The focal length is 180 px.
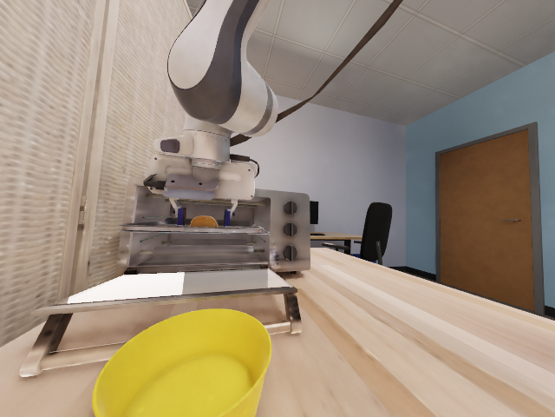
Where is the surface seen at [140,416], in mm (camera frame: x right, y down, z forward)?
(-98, 150, 126)

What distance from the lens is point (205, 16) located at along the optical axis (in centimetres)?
18.6

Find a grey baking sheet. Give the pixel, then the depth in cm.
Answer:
(231, 228), 32.9 cm

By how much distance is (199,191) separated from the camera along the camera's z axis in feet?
1.054

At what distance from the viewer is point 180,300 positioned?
0.211 meters

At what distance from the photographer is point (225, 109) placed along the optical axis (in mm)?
216

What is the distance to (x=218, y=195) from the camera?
1.191 feet

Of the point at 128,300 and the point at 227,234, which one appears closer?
the point at 128,300

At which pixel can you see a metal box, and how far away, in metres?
[202, 273], 0.358 metres

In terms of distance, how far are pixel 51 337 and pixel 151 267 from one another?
0.190 meters

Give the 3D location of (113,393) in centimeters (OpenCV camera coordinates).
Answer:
(-11.1, 12.6, 11.9)

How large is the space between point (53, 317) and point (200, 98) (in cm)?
27.3

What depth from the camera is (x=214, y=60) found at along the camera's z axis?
18.5cm

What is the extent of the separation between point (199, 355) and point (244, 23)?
353 mm

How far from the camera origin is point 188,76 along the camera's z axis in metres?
0.191

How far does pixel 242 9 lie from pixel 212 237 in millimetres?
592

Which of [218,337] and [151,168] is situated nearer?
[218,337]

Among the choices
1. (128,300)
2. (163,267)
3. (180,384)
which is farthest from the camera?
(163,267)

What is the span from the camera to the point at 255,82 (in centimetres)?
23.9
